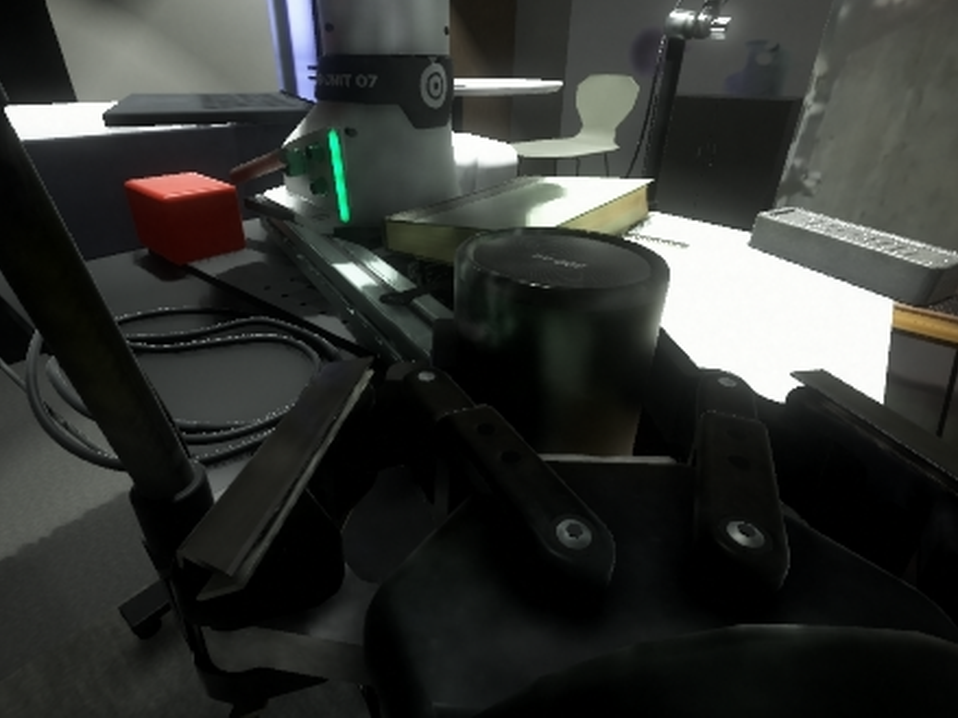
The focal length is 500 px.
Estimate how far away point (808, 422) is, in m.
0.11
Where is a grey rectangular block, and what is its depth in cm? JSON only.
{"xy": [869, 249], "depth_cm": 34.1}
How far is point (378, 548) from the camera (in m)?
0.22
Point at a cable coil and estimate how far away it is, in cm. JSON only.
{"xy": [228, 433], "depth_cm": 26.7}
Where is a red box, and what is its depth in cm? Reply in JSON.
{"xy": [173, 232], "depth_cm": 46.5}
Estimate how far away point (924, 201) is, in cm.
110.9
